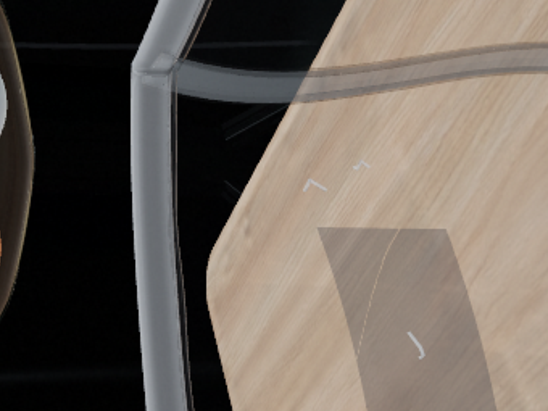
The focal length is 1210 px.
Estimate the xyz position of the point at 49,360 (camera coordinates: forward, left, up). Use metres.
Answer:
(1.823, 0.341, -0.234)

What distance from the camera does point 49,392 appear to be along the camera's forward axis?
1711mm

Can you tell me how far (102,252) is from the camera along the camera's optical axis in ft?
6.388

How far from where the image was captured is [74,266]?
1918 mm

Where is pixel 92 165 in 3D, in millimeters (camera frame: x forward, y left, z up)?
(1676, 252, 56)

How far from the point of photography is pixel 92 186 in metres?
1.715

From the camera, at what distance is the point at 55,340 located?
6.076 feet

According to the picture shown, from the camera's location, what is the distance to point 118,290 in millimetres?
1928

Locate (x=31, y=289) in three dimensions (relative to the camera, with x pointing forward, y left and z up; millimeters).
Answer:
(1870, 377, -130)

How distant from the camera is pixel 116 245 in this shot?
77.19 inches

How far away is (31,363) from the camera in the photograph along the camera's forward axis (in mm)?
1806

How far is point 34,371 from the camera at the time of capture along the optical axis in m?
1.783
